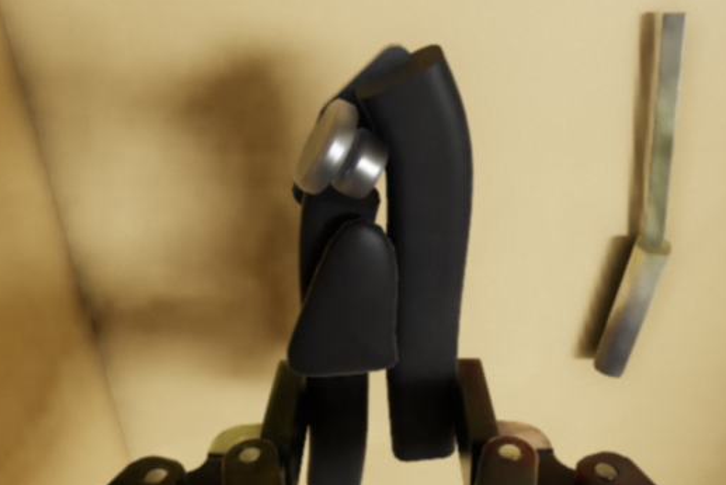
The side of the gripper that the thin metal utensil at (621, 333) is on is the right.
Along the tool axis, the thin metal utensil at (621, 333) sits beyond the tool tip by 4 centimetres.
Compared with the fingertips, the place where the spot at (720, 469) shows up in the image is lower.
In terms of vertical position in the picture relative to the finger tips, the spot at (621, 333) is further up.
